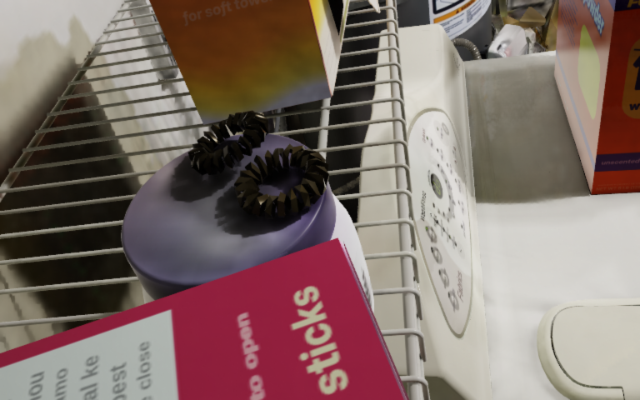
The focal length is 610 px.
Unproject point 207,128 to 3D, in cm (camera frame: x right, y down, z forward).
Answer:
(-18.3, -11.6, 99.7)

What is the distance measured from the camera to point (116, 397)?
0.370ft

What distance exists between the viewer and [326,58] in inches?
16.73

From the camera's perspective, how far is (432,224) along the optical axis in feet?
2.067

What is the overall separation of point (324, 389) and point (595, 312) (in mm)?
590

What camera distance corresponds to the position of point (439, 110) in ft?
2.664

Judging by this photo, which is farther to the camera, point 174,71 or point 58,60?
point 174,71

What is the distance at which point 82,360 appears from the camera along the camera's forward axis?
0.121 metres

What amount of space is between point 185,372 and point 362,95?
3.864 feet

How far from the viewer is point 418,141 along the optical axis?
2.301ft

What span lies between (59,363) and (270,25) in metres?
0.314

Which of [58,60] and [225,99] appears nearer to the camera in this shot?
[225,99]

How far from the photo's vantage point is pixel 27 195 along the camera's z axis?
52.9 centimetres

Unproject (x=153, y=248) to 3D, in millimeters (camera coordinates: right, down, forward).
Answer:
(-64, 19, 238)

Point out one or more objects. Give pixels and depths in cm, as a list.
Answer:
- hose [466,45]: 116.2 cm

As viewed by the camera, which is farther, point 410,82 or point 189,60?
point 410,82

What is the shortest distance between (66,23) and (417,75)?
0.488 meters

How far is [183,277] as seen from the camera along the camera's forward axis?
0.733ft
